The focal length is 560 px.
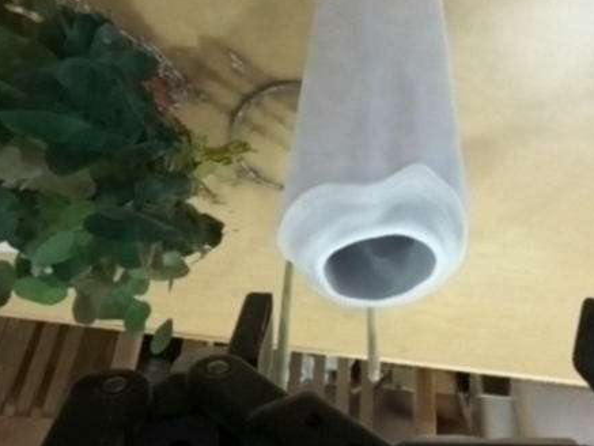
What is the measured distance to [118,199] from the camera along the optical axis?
327 mm

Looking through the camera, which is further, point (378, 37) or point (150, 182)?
point (150, 182)

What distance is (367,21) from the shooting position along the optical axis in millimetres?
271

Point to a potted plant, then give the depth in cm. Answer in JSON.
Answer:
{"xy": [36, 108], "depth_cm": 25.9}

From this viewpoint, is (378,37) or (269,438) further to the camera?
(378,37)

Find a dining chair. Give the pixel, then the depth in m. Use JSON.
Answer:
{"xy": [22, 442], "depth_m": 0.900}

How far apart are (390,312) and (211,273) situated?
236 mm

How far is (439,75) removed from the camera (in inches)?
10.14

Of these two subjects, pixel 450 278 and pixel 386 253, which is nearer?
pixel 386 253

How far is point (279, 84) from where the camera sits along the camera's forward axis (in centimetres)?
48.7

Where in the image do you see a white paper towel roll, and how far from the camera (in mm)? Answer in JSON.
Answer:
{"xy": [401, 172], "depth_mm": 197}

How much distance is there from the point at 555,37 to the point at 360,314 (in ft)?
1.352

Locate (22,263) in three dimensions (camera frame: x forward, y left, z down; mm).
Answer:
(485, 233, 35)

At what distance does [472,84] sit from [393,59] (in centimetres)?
24.9

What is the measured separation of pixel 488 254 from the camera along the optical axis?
62.8 cm

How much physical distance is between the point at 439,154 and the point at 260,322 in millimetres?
109

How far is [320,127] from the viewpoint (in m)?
0.229

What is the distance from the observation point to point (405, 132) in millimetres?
212

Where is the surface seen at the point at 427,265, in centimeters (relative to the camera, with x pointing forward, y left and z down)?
(22.3, -5.3, 1.7)

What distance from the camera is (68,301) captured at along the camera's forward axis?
748mm
